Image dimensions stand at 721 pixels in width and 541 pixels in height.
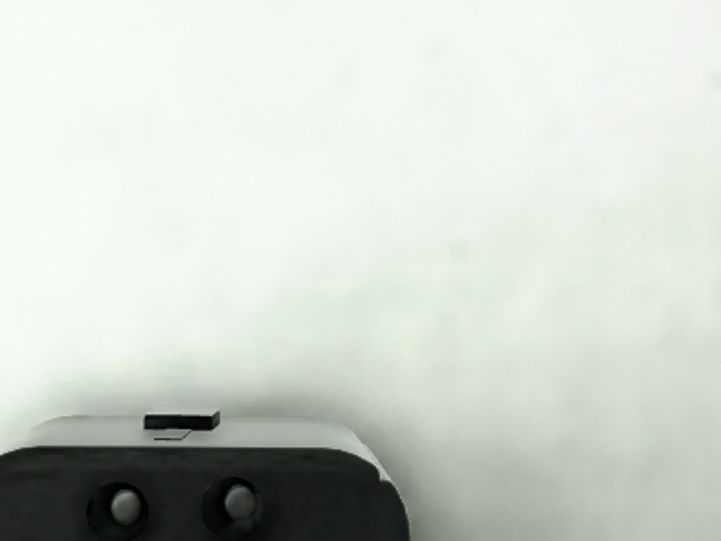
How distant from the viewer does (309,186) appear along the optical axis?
8.22 inches

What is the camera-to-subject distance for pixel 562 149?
8.32 inches

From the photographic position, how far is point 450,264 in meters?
0.21

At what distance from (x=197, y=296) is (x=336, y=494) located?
0.158 ft

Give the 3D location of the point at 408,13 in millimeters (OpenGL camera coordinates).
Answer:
(6, 33, -210)

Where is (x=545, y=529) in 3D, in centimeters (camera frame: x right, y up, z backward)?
(2.4, -3.4, -21.1)

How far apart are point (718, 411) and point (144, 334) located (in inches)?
2.96

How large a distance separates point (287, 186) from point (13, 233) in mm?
36

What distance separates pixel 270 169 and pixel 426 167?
20 millimetres

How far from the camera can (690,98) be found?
0.698 feet

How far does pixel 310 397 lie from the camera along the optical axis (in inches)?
8.22

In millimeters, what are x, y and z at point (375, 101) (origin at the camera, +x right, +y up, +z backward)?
(2, 22, -210)

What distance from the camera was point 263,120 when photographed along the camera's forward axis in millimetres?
208

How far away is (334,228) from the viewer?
0.21 m

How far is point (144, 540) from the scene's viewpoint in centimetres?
16.7

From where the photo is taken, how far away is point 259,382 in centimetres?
20.8
